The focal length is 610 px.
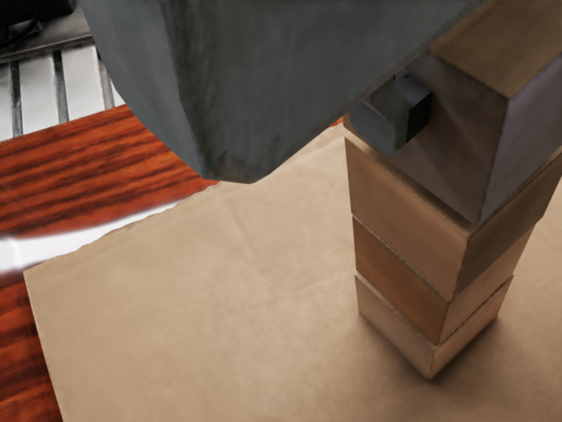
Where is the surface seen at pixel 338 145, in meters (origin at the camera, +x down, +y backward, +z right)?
(-0.048, -0.449, 0.042)

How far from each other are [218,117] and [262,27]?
0.01 meters

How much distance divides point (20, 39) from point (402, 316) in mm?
419

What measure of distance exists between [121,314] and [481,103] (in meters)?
0.31

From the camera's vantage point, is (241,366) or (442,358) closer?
(442,358)

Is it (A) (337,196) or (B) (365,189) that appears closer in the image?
(B) (365,189)

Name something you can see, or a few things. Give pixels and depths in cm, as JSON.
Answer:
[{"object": "wooden block", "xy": [378, 256], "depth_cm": 28.7}]

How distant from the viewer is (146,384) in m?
0.38

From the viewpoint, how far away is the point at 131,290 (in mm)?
409

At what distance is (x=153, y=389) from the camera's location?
37.3 centimetres

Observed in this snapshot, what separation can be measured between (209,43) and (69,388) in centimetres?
34.6

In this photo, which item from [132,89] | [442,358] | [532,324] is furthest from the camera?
[532,324]

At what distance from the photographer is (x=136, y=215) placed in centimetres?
45.2

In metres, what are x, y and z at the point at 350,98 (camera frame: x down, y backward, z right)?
(-0.022, -0.119, 0.014)

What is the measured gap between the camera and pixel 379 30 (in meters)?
0.11

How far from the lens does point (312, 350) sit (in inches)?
14.71

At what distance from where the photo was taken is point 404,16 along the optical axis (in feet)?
0.37

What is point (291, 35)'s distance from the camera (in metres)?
0.10
